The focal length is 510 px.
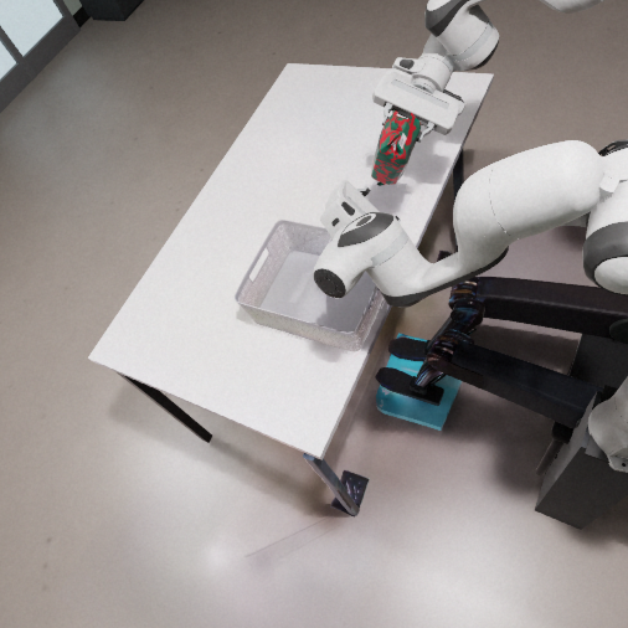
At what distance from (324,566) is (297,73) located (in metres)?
1.80

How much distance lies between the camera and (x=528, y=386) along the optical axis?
132.0 cm

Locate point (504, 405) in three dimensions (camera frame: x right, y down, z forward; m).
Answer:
(0.695, 0.337, 1.879)

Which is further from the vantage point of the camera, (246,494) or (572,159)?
(246,494)

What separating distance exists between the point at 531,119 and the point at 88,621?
115.98 inches

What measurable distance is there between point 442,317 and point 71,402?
68.21 inches

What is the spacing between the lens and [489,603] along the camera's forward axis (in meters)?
1.56

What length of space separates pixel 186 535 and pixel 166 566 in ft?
0.42

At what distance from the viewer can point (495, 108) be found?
270.4 centimetres

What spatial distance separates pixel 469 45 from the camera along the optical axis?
3.674ft

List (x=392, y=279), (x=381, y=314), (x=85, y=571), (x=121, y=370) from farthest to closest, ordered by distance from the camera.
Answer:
(x=85, y=571) > (x=121, y=370) > (x=381, y=314) > (x=392, y=279)

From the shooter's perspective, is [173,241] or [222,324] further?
[173,241]

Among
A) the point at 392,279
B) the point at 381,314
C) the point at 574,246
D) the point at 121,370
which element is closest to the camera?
the point at 392,279

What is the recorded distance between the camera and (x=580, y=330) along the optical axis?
1.48 metres

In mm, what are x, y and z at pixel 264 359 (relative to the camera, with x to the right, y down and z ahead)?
(-131, 119, 1315)

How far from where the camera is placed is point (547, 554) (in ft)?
5.25

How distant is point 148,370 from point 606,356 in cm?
127.3

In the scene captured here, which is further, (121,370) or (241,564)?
(241,564)

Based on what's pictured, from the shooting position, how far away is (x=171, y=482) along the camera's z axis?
1.99 m

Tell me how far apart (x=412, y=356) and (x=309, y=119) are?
3.114ft

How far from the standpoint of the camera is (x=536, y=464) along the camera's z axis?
1.75m

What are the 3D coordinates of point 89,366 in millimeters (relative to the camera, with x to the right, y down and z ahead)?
(-1095, 257, 2400)

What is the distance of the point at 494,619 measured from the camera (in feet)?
5.03
